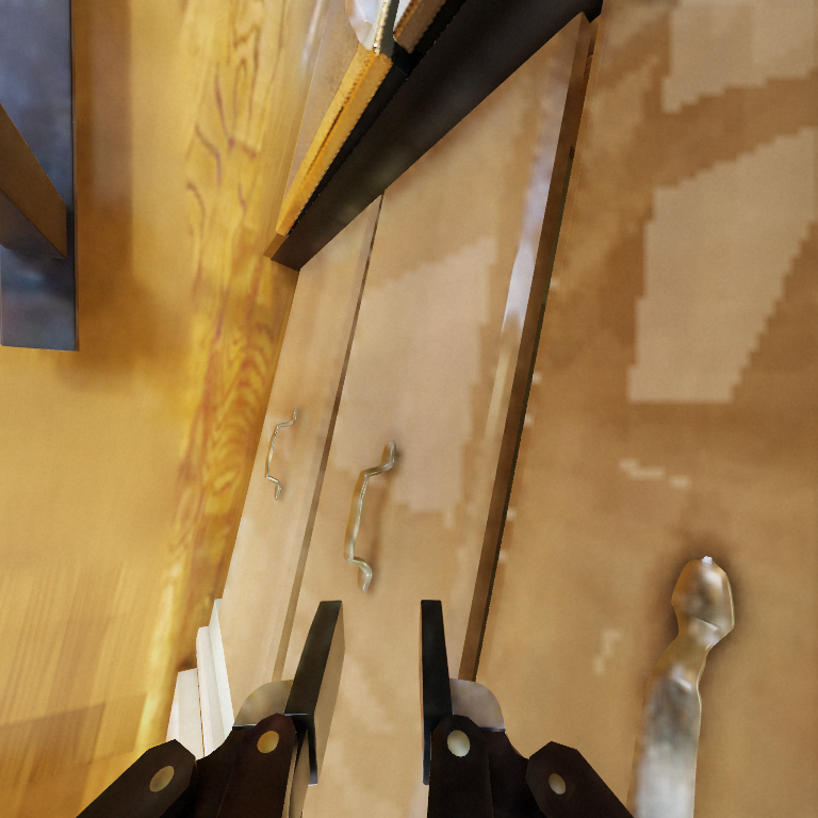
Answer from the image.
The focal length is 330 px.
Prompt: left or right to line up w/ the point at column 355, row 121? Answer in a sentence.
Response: Horizontally, the point at column 355, row 121 is offset from the gripper to the left.

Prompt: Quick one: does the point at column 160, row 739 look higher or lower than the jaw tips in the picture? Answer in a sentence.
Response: The point at column 160, row 739 is lower in the picture.

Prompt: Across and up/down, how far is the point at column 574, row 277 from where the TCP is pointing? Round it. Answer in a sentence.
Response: In the plane at right angles to the fingers, the tool must move to align with the point at column 574, row 277 by 9cm to the right and 13cm up.

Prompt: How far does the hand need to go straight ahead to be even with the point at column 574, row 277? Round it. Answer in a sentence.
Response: Only counting the approach direction, the point at column 574, row 277 is forward of the fingertip plane by 8cm.

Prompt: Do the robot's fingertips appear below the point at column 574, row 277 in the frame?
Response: Yes.

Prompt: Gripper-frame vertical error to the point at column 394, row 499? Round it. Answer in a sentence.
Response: The up/down move of the end effector in its own frame that lines it up with the point at column 394, row 499 is 2cm down.

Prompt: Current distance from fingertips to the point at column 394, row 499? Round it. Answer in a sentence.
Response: The distance from the fingertips to the point at column 394, row 499 is 14cm.

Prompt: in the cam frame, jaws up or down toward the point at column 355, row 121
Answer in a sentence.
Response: The gripper, to aim squarely at the point at column 355, row 121, must move in the image up.

